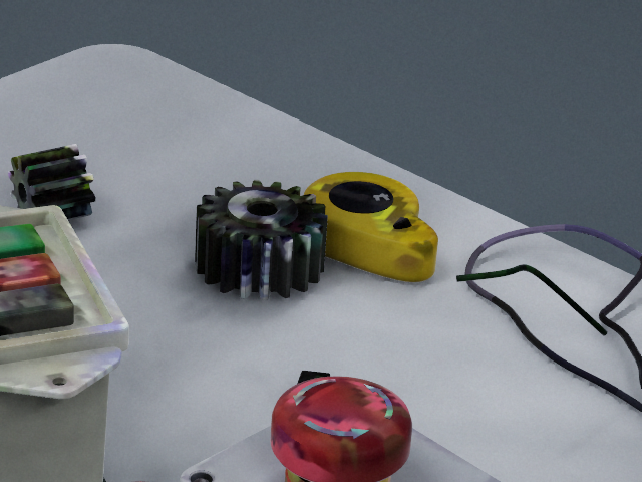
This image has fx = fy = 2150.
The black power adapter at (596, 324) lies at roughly 28 inches from the camera.
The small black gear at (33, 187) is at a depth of 33 inches.
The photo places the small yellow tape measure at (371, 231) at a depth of 33 inches.
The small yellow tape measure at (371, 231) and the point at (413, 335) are 2 inches apart.
